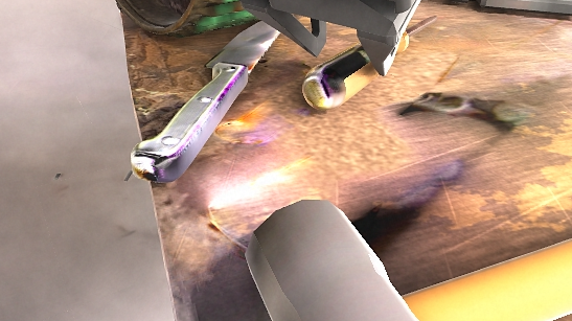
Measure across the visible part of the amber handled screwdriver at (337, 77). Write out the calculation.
True size ≈ 2.8 cm
Edges: (326, 59), (349, 98)
Size in the image = √((349 − 326)² + (98 − 59)²) = 45 px
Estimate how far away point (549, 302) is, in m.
0.12
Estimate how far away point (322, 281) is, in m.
0.11
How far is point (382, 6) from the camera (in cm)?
19.8
